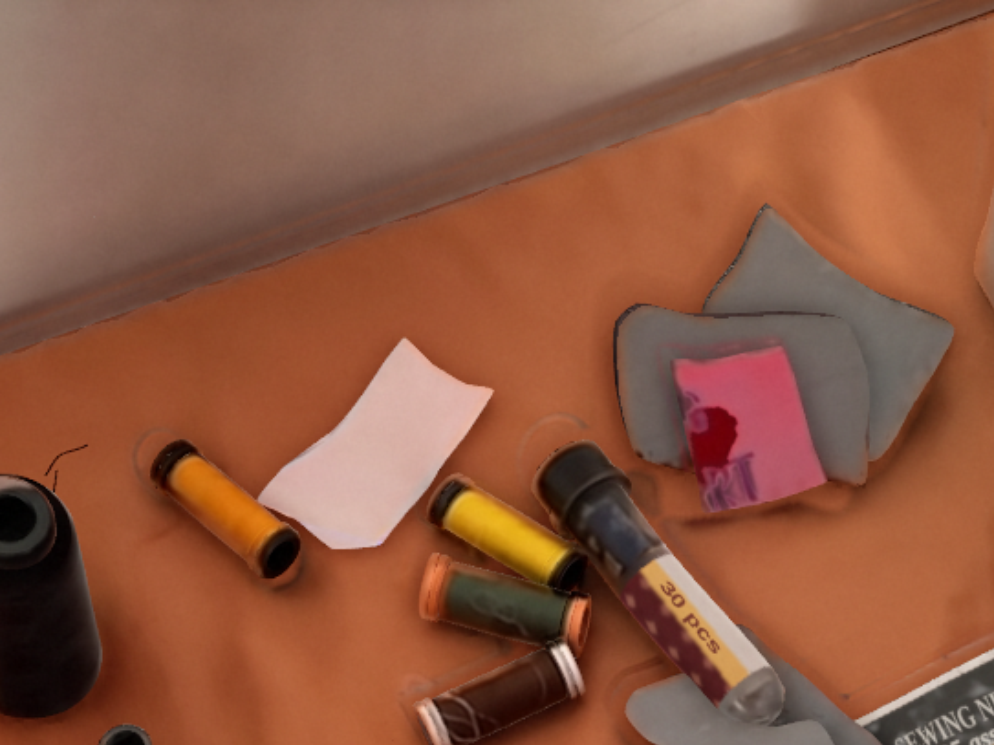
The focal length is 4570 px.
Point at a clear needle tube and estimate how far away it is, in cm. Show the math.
Position in the image: (608, 507)
Opposite edges: (648, 633), (700, 589)
Apparent size = √((700 − 648)² + (633 − 589)²) = 68 px
True size ≈ 2.5 cm
Distance from the camera = focal length × true size / apparent size = 4570 × 2.5 / 68 = 168.0 cm
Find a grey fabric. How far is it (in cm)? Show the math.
Position in the image: (725, 427)
Opposite edges: (621, 409), (869, 409)
Apparent size = 869 − 621 = 248 px
True size ≈ 9.1 cm
Distance from the camera = focal length × true size / apparent size = 4570 × 9.1 / 248 = 167.7 cm
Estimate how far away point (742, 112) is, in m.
1.762
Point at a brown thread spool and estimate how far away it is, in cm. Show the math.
Position in the image: (551, 669)
Opposite edges: (423, 733), (576, 663)
Apparent size = √((576 − 423)² + (733 − 663)²) = 168 px
True size ≈ 6.0 cm
Distance from the camera = focal length × true size / apparent size = 4570 × 6.0 / 168 = 163.2 cm
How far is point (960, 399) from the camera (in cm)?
169.6
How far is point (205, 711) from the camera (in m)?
1.625
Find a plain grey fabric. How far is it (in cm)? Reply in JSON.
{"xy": [914, 335], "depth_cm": 169.1}
